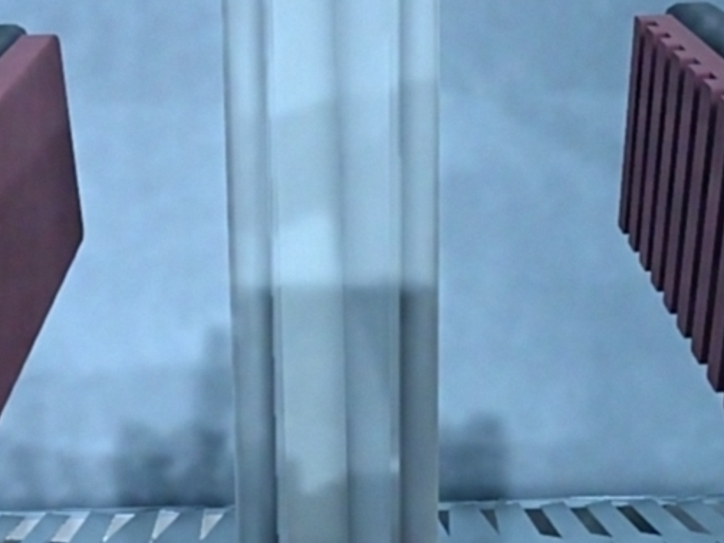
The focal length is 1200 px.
what depth is the spot at 118,10 at
(Unit: inches)
Answer:
15.6
Please estimate how far the spot at 118,10 lies from the spot at 266,486. (Unit: inches)
Answer:
13.0
Which of the spot at 266,486 and the spot at 688,466 is the camera farther from?
Answer:
spot at 688,466
Tell me the distance from the camera to the spot at 566,32. (Unit: inches)
Answer:
15.8
